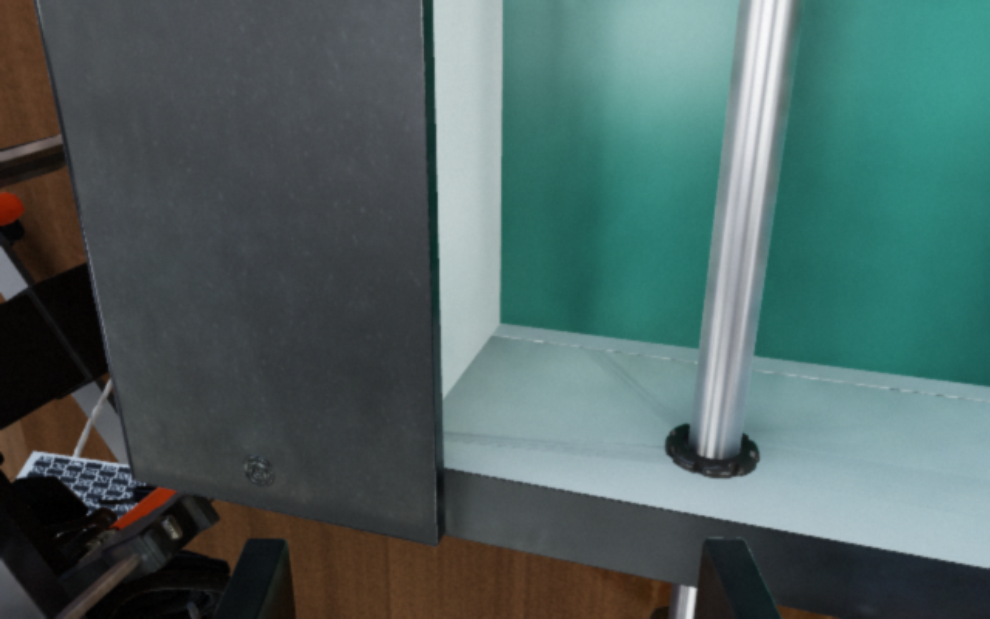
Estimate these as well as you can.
Question: Do you know how far the fingertips are from the point at (157, 119)?
Answer: 15.1 centimeters

Question: How far is the foosball rod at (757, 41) in front of your fingers, counting only the direction they point?
Answer: 8.1 centimeters

Question: Relative to the claw's center line in the wrist camera, how far up or down is the foosball rod?
Answer: Up: 9.1 centimeters

Question: To reach the point at (96, 133), how far do I go left or right, up or down, forward or back?
Answer: Left: 11.4 centimeters, then up: 6.4 centimeters, then forward: 10.3 centimeters

Question: Is the foosball rod located at the right of the gripper, in this picture?
Answer: Yes

Question: Looking at the image, how far left or right of the fingertips is the point at (149, 384)?
Answer: Left: 11.2 centimeters

